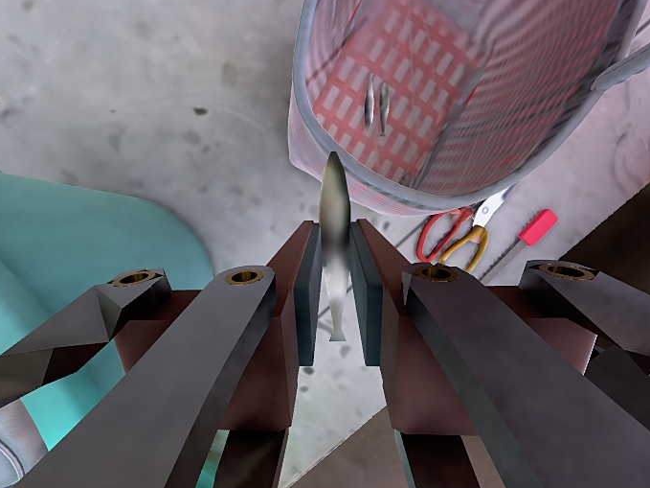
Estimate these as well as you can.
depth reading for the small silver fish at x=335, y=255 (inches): 4.1
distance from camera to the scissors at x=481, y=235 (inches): 16.2
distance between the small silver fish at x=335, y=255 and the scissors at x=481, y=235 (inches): 15.2
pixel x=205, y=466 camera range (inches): 15.6
